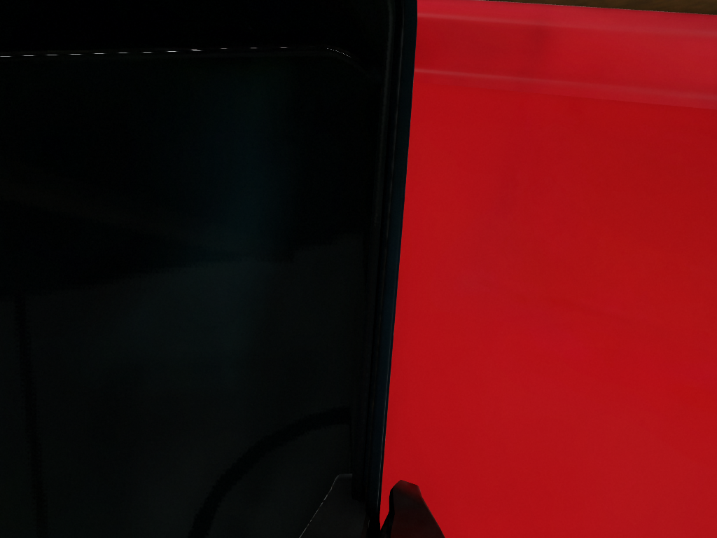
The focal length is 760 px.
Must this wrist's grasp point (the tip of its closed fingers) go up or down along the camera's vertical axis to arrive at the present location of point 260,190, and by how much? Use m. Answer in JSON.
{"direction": "up", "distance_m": 0.047}

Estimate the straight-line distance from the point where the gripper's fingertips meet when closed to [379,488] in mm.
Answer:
15

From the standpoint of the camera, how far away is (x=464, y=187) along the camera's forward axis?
20.5 cm

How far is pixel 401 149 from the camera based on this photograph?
3.64 inches

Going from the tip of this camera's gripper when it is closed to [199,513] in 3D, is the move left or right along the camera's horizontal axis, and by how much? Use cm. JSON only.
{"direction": "left", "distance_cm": 2.9}

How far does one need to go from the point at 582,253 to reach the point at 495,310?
27 millimetres

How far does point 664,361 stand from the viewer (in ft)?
0.60

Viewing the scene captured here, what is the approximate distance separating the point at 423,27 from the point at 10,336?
0.13 metres

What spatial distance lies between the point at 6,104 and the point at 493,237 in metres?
0.12

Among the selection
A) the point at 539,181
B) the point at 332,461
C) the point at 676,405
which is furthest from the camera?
the point at 539,181

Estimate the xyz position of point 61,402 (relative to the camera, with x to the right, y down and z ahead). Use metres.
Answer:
(-0.053, 0.024, 0.137)

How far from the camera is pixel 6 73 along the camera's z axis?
0.15 metres

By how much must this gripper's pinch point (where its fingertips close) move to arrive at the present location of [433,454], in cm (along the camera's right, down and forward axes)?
(1.6, 1.4, 8.8)

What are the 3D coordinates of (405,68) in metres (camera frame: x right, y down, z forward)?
(0.006, -0.025, 0.094)

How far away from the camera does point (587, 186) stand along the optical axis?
0.20 meters

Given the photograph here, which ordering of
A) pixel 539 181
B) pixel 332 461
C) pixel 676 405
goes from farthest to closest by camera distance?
pixel 539 181, pixel 676 405, pixel 332 461

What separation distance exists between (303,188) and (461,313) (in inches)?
3.02

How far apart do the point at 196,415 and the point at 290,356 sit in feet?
0.06

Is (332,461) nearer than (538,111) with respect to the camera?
Yes

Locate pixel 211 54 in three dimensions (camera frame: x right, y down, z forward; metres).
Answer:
(-0.028, -0.040, 0.142)

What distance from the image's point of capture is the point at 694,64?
19.2 cm

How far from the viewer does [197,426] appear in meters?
0.13

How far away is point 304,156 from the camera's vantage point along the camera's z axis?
0.14 meters

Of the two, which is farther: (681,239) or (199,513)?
(681,239)

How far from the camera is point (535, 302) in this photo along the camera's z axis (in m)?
0.19

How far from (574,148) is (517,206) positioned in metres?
0.02

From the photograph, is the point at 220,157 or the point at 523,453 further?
the point at 523,453
